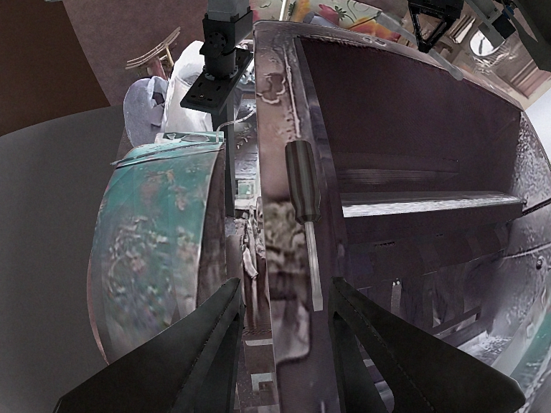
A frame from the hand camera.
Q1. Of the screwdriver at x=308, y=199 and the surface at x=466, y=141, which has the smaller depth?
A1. the screwdriver at x=308, y=199

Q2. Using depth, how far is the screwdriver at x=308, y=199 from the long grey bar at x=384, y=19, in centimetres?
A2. Around 28.4 cm.

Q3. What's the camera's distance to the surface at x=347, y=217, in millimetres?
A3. 286 mm or so.

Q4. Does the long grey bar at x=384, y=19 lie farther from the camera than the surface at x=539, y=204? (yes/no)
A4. No.

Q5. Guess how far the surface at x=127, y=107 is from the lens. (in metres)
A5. That's 1.051 m.

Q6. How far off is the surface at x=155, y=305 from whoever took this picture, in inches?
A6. Roughly 7.9 in.

